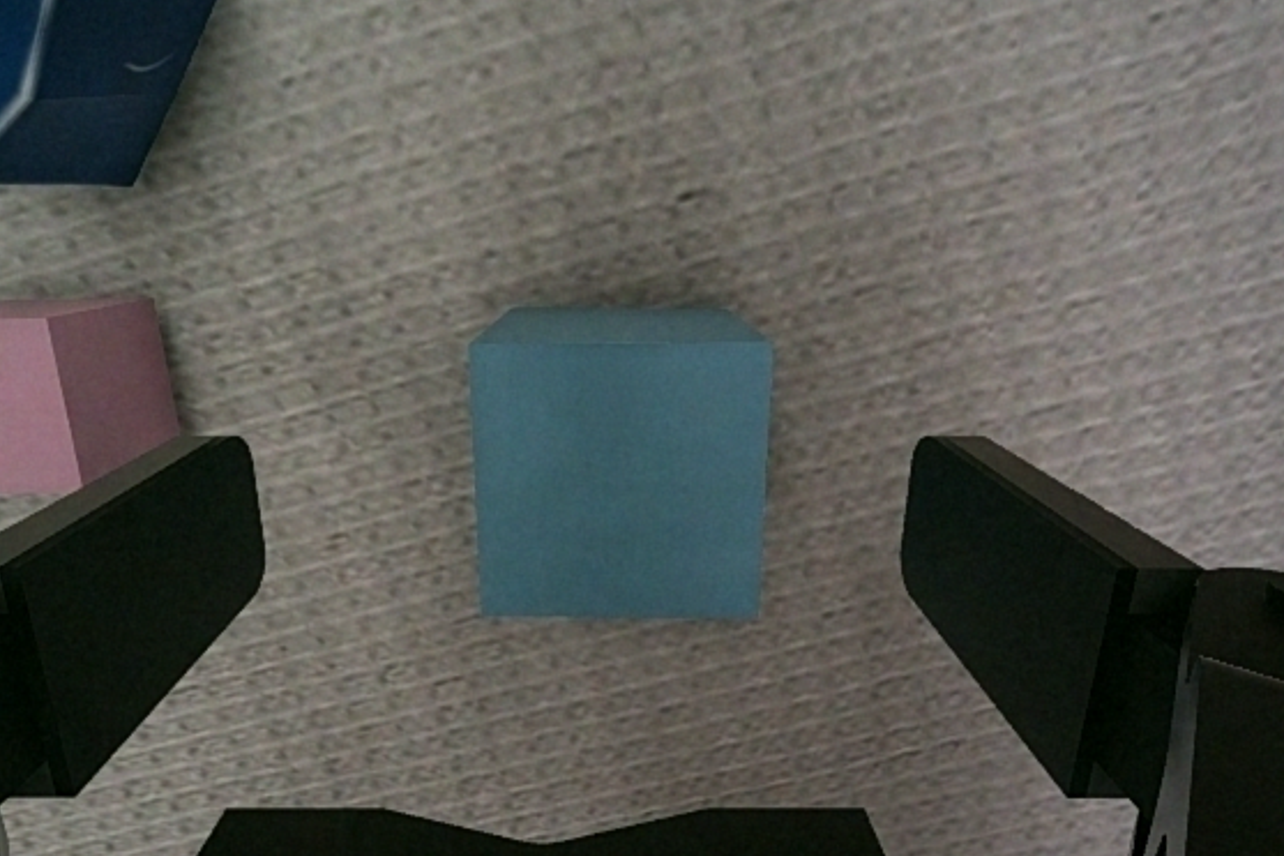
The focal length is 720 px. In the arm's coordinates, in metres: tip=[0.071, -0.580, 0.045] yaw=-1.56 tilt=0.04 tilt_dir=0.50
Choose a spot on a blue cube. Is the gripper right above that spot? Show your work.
Blue cube: pixel (621, 485)
Spot straight below the gripper: (589, 442)
Gap right in the image ~ 0.006 m
Gap up in the image ~ -0.007 m
Image right, in the arm's axes = (cos(yaw), sin(yaw)) = (cos(-1.56), sin(-1.56)) = (0.011, -1.000)
Image up, in the arm's axes = (-sin(yaw), cos(yaw)) = (1.000, 0.011)
Move = gap right * image right + gap up * image up = 0.006 * (0.011, -1.000) + (-0.007) * (1.000, 0.011) = (-0.007, -0.006) m
Target = tip + move = (0.071, -0.580) + (-0.007, -0.006) = (0.064, -0.586) m
Length of the move = sqrt((-0.007)**2 + (-0.006)**2) = 0.009 m
Lined up (within 0.02 m)? 0.009 < 0.02, so yes
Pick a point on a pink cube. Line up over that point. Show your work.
Pink cube: pixel (93, 400)
Spot straight below the gripper: (589, 442)
Gap right in the image ~ -0.102 m
Gap up in the image ~ 0.001 m
Image right, in the arm's axes = (cos(yaw), sin(yaw)) = (cos(-1.56), sin(-1.56)) = (0.011, -1.000)
Image up, in the arm's axes = (-sin(yaw), cos(yaw)) = (1.000, 0.011)
Move = gap right * image right + gap up * image up = -0.102 * (0.011, -1.000) + 0.001 * (1.000, 0.011) = (0.000, 0.102) m
Target = tip + move = (0.071, -0.580) + (0.000, 0.102) = (0.071, -0.478) m
Length of the move = sqrt(0.000**2 + 0.102**2) = 0.102 m
Lined up already (within 0.02 m)? 0.102 >= 0.02, so no
